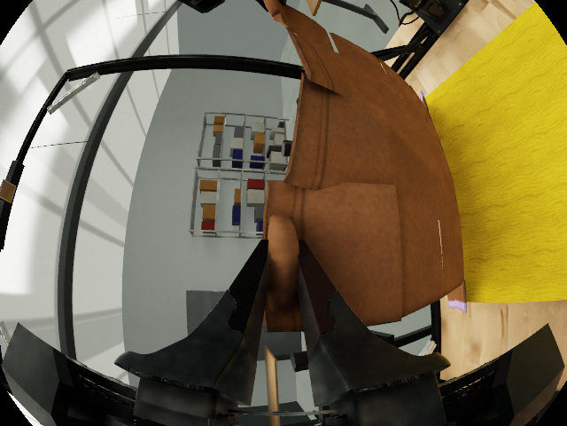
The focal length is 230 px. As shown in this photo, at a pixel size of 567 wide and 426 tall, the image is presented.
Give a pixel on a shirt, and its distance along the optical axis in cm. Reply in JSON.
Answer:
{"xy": [397, 185], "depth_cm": 13.4}

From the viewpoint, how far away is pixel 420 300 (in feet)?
0.40

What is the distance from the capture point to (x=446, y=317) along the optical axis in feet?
1.34

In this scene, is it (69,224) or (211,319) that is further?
(69,224)

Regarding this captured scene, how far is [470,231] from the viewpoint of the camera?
11.61 inches

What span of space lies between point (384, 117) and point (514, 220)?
0.945ft

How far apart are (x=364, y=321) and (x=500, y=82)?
0.42 meters

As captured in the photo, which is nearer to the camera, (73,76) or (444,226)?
(444,226)

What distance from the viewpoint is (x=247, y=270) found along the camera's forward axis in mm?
84

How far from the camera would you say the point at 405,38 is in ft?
1.67

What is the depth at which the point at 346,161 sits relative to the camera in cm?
12.4

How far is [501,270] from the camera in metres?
0.23

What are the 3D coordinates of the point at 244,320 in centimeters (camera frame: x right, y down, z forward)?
(-1.2, 3.3, 6.3)

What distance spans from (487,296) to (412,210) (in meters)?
0.30

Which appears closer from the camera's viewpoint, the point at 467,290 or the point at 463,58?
the point at 467,290

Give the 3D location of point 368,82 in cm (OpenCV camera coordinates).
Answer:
(7.7, -11.9, 17.3)

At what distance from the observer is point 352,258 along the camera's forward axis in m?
0.11

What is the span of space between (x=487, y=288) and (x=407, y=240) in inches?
11.90
